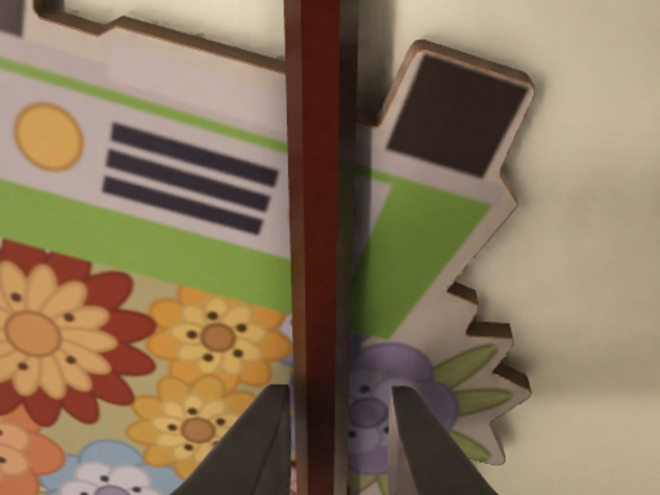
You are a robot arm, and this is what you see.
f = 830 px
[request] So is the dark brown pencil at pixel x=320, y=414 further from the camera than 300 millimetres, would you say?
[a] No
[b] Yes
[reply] a
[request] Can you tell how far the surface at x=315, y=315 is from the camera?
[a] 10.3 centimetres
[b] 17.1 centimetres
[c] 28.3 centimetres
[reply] a
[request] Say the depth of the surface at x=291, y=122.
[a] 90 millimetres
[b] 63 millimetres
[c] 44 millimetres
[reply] a
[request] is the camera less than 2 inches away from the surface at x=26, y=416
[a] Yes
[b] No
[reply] b
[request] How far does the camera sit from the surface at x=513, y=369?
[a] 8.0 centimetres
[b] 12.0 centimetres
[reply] b
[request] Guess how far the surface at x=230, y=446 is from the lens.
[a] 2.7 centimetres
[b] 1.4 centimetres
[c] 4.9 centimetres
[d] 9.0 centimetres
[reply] d
